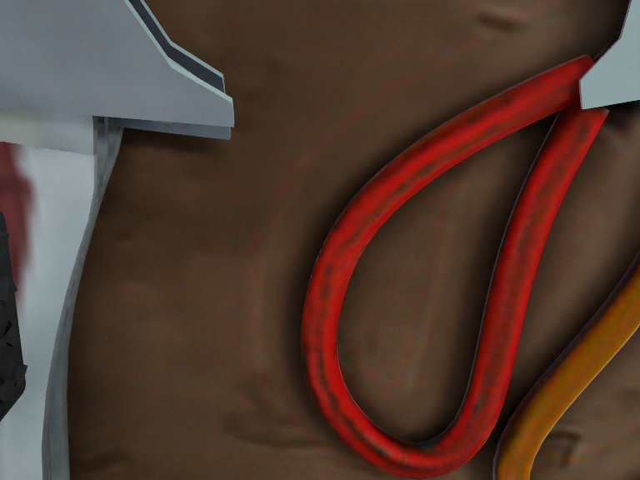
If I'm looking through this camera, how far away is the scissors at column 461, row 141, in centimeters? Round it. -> The camera is 16 cm from the scissors at column 461, row 141.
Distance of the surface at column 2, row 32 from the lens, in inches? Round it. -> The depth is 4 in.
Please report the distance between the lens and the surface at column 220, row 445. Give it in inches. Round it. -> Its depth is about 8 in.
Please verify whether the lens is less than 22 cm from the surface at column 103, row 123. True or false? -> True
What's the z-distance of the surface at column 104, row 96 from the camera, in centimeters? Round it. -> About 12 cm from the camera.
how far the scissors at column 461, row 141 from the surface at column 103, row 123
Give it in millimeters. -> About 77 mm, straight-line.
